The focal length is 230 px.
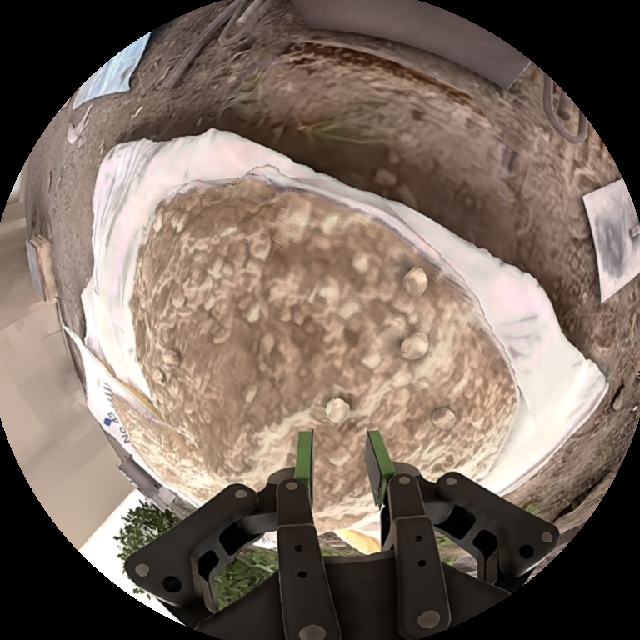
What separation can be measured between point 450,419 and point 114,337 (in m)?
0.529

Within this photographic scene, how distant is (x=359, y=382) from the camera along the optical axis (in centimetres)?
15.1

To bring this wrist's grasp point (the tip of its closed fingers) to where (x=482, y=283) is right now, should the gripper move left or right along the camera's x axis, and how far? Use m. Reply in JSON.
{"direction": "right", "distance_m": 0.101}

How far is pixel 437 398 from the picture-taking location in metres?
0.151

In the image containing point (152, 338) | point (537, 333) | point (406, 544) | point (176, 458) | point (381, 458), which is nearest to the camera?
point (406, 544)

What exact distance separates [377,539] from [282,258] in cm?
52.5

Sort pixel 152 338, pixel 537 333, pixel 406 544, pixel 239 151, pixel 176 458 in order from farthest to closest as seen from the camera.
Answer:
1. pixel 176 458
2. pixel 152 338
3. pixel 239 151
4. pixel 537 333
5. pixel 406 544

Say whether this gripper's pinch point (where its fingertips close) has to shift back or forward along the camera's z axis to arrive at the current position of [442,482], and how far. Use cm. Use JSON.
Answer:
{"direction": "back", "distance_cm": 5.1}

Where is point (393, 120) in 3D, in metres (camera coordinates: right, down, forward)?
(0.060, -0.162, 0.131)

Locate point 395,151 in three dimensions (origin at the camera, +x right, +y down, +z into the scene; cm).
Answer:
(5.9, -13.1, 13.9)

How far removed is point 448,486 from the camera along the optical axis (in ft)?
0.202

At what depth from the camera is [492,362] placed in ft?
0.484

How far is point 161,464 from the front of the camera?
429mm

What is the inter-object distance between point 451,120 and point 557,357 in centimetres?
21.6

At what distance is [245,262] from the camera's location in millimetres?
161

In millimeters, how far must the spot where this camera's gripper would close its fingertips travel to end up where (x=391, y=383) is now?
60

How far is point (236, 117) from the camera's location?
15.5cm

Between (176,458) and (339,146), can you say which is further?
(176,458)

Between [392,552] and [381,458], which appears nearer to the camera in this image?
[392,552]

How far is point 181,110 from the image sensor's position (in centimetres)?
16.8

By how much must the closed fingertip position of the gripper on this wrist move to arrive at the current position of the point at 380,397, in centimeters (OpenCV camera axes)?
(3.2, -1.5, 3.9)

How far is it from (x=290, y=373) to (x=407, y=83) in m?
0.259

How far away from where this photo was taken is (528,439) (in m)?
0.154

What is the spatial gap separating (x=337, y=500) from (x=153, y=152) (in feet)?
1.278

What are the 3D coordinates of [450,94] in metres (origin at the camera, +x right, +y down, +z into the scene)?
(0.110, -0.189, 0.103)

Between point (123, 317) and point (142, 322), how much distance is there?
0.307 ft

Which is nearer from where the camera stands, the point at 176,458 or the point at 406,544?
the point at 406,544
